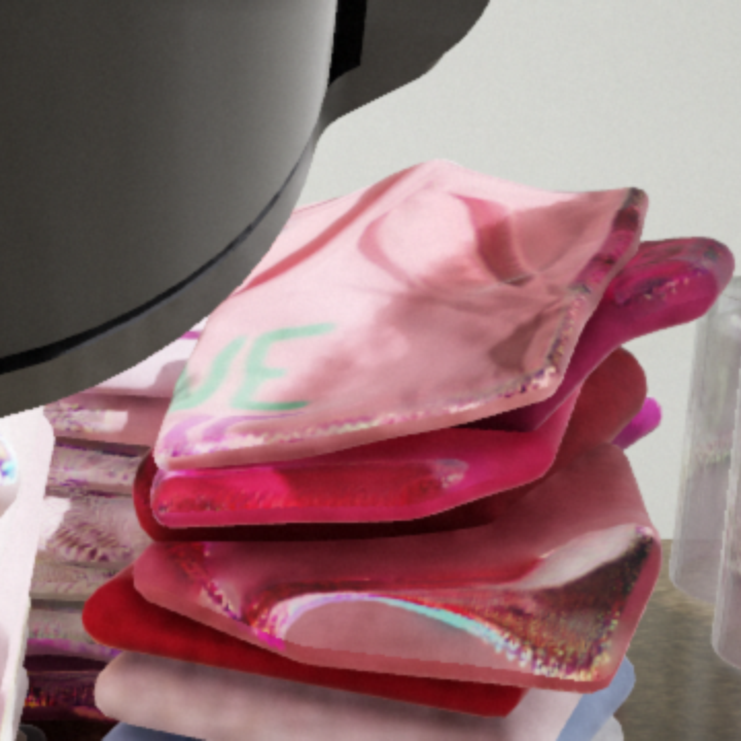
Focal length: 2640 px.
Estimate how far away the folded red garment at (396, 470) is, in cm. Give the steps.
True span ≈ 10.9 cm
Endpoints: (156, 519), (561, 437)
Apparent span = √((561 - 156)² + (519 - 437)²) = 413 px
Depth = focal length × true span / apparent span = 2640 × 10.9 / 413 = 69.7 cm
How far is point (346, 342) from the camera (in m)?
0.731
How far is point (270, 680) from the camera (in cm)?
71.9
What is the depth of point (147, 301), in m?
0.318
